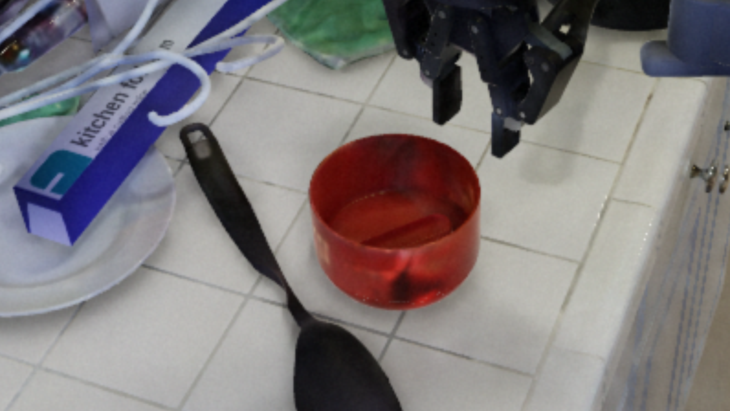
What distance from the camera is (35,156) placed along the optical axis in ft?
3.808

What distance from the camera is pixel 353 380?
3.160 feet

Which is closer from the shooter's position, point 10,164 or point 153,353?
point 153,353

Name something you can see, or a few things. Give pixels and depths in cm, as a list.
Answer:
- black cooking utensil [349, 400]: 95.6 cm
- red bowl [397, 235]: 106.2 cm
- white hanger [114, 55]: 114.4 cm

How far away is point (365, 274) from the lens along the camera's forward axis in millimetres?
1006

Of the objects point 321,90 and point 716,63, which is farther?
point 321,90

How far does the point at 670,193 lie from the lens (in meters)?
1.122

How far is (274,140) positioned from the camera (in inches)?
46.34

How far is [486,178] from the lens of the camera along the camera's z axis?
1.134 m

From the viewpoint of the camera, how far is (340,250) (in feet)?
3.295

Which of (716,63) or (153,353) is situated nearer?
(716,63)

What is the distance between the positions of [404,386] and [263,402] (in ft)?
0.316

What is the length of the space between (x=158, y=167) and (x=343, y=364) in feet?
0.833

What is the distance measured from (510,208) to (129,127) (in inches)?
11.68

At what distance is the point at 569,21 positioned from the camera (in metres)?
1.088

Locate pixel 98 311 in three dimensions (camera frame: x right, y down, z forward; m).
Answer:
(-0.193, 0.076, 1.055)

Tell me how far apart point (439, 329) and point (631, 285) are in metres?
0.143

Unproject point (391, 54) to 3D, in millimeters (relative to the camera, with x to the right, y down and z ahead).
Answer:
(23, -130, 1249)
